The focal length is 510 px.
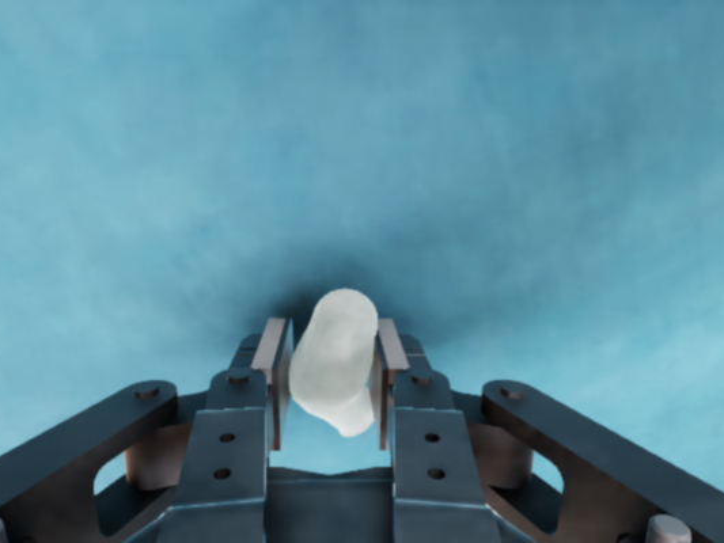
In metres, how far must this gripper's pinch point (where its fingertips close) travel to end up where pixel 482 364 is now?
0.055

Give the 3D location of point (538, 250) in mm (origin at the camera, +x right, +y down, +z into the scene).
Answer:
(52, -6, 152)

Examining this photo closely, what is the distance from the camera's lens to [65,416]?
0.174 metres

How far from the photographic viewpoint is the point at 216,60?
12.0 cm

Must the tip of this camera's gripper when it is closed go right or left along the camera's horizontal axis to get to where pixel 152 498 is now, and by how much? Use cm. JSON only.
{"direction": "left", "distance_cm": 3.3}

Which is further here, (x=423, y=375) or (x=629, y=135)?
(x=629, y=135)

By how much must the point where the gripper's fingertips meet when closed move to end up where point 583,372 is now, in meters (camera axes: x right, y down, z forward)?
(0.085, 0.009, 0.027)

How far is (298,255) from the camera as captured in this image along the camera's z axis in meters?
0.148

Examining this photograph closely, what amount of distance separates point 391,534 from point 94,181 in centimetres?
11.5

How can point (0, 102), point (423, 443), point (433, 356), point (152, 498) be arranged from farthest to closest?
1. point (433, 356)
2. point (0, 102)
3. point (152, 498)
4. point (423, 443)

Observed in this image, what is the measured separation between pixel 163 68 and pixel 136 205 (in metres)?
0.038

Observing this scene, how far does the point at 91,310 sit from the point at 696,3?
18.0cm

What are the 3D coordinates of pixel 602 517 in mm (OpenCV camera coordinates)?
(39, 40, 85)

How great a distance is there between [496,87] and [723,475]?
0.188 meters

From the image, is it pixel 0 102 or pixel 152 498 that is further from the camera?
pixel 0 102

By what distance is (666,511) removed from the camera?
0.075 meters

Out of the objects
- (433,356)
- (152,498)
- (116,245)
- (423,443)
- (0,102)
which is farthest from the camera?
(433,356)

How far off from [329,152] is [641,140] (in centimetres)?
8.2

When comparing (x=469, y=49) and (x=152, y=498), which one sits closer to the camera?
(x=152, y=498)

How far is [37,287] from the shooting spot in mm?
148

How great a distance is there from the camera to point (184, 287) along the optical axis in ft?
0.495

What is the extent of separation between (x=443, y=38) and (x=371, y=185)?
40 millimetres

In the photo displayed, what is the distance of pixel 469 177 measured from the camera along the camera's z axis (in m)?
0.139

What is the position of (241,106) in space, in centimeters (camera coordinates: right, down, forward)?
(-3.0, -4.1, 12.6)

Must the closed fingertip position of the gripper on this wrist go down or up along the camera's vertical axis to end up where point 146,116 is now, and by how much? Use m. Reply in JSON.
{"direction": "up", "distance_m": 0.065}

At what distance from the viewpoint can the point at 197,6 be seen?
0.114 metres

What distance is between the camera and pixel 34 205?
135 mm
